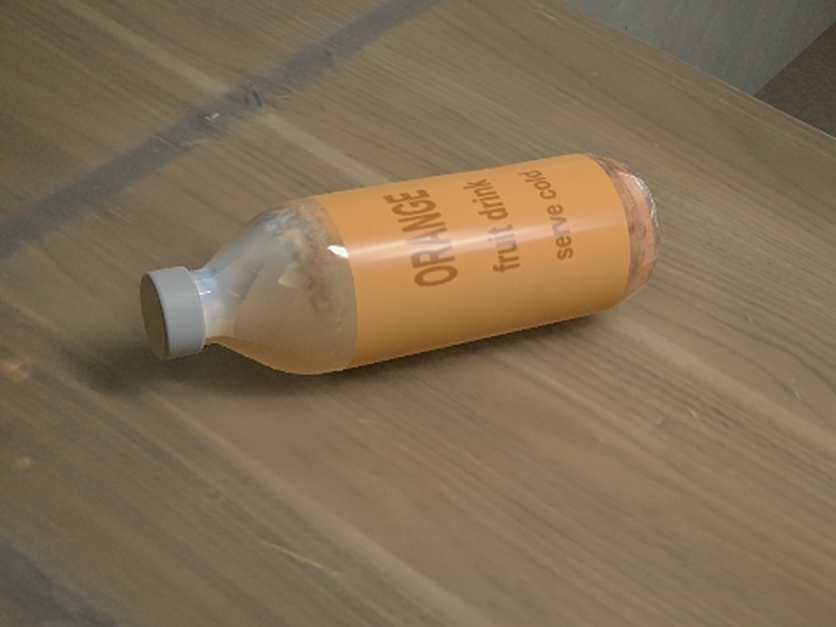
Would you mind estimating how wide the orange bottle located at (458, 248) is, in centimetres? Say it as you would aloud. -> Seven centimetres
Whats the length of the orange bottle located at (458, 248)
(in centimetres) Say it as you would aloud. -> Nineteen centimetres
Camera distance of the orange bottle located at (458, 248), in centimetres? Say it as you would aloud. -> Fifty-five centimetres
